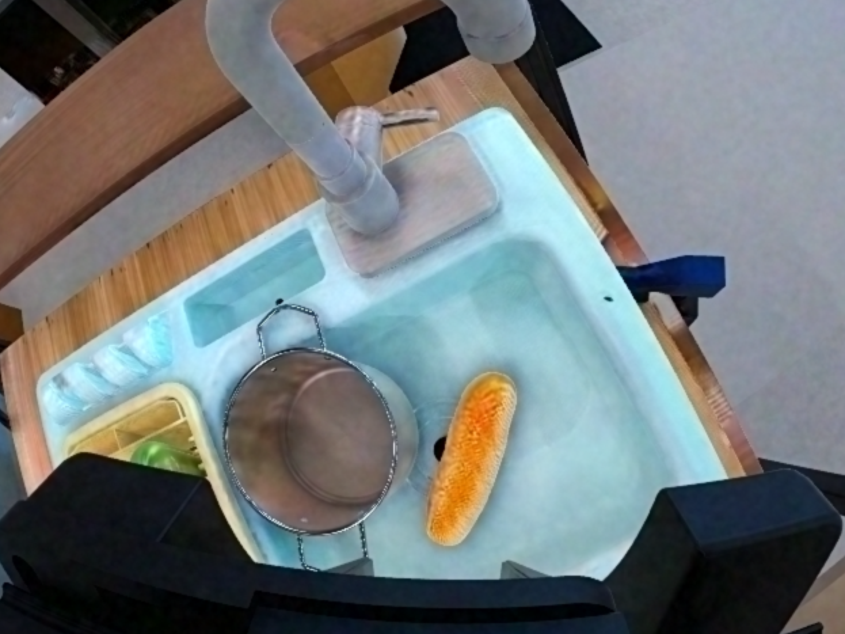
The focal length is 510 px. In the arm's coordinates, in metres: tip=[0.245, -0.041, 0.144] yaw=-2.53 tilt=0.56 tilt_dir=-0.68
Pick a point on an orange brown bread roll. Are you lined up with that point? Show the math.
Orange brown bread roll: at (456, 511)
Going straight down, the gripper lands at: (479, 498)
Offset right in the image ≈ -0.012 m
Offset up in the image ≈ -0.006 m
Image right, in the arm's axes = (cos(yaw), sin(yaw)) = (cos(-2.53), sin(-2.53)) = (-0.819, -0.574)
Image up, in the arm's axes = (-sin(yaw), cos(yaw)) = (0.574, -0.819)
Move = offset right * image right + offset up * image up = -0.012 * (-0.819, -0.574) + (-0.006) * (0.574, -0.819) = (0.006, 0.012) m
Goal = tip + move = (0.245, -0.041) + (0.006, 0.012) = (0.251, -0.029) m
Distance to move = sqrt(0.006^2 + 0.012^2) = 0.013 m
Lined up (within 0.02 m)? 0.013 < 0.02, so yes
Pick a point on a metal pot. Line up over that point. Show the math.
Metal pot: at (354, 424)
Going straight down, the gripper lands at: (479, 498)
Offset right in the image ≈ -0.078 m
Offset up in the image ≈ 0.038 m
Image right, in the arm's axes = (cos(yaw), sin(yaw)) = (cos(-2.53), sin(-2.53)) = (-0.819, -0.574)
Image up, in the arm's axes = (-sin(yaw), cos(yaw)) = (0.574, -0.819)
Move = offset right * image right + offset up * image up = -0.078 * (-0.819, -0.574) + 0.038 * (0.574, -0.819) = (0.086, 0.014) m
Goal = tip + move = (0.245, -0.041) + (0.086, 0.014) = (0.331, -0.027) m
Distance to move = sqrt(0.086^2 + 0.014^2) = 0.087 m
Lined up before the move (within 0.02 m)? 0.087 >= 0.02, so no
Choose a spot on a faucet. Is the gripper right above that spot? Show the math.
Faucet: at (425, 181)
Going straight down, the gripper lands at: (479, 498)
Offset right in the image ≈ -0.025 m
Offset up in the image ≈ 0.165 m
Image right, in the arm's axes = (cos(yaw), sin(yaw)) = (cos(-2.53), sin(-2.53)) = (-0.819, -0.574)
Image up, in the arm's axes = (-sin(yaw), cos(yaw)) = (0.574, -0.819)
Move = offset right * image right + offset up * image up = -0.025 * (-0.819, -0.574) + 0.165 * (0.574, -0.819) = (0.115, -0.121) m
Goal = tip + move = (0.245, -0.041) + (0.115, -0.121) = (0.360, -0.162) m
Distance to move = sqrt(0.115^2 + (-0.121)^2) = 0.167 m
Lined up (within 0.02 m)? 0.167 >= 0.02, so no
